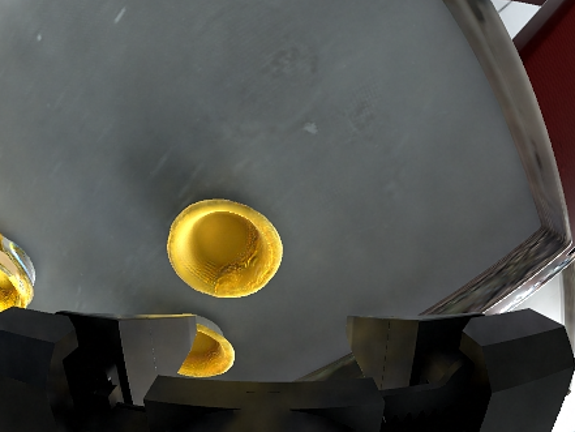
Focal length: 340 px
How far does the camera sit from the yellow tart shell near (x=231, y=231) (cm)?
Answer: 19.6 cm from the camera.
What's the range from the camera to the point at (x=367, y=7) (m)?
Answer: It's 0.142 m away.
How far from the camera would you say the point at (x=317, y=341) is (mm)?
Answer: It's 250 mm away.
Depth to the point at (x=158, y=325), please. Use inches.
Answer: 4.6 in from the camera.
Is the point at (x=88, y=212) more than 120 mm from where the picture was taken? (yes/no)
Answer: yes
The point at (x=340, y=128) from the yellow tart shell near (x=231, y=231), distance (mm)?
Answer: Looks like 86 mm.
